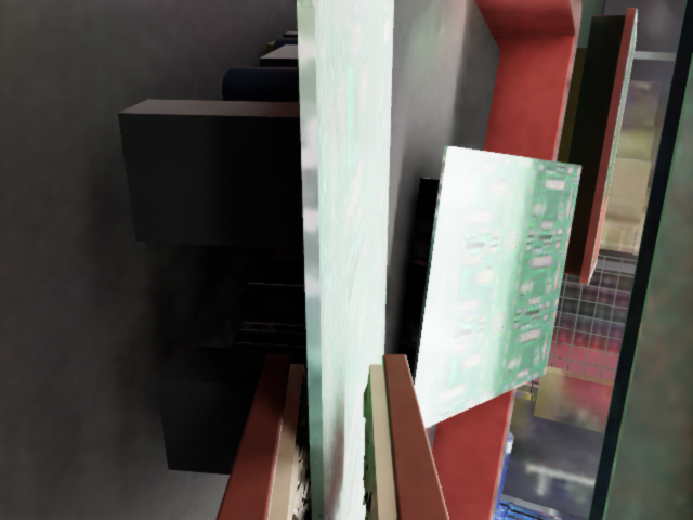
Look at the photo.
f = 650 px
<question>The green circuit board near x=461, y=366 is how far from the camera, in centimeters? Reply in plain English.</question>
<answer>In camera coordinates, the green circuit board near x=461, y=366 has a depth of 32.3 cm.</answer>
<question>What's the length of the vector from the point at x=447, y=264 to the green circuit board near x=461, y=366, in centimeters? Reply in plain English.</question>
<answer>The straight-line distance between the point at x=447, y=264 and the green circuit board near x=461, y=366 is 6.0 cm.</answer>
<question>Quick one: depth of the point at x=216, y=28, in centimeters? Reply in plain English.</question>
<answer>The point at x=216, y=28 appears at a camera distance of 14.6 cm.</answer>
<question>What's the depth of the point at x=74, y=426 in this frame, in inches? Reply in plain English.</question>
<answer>The point at x=74, y=426 is at a depth of 5.0 in.</answer>
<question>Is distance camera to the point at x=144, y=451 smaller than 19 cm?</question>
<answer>yes</answer>
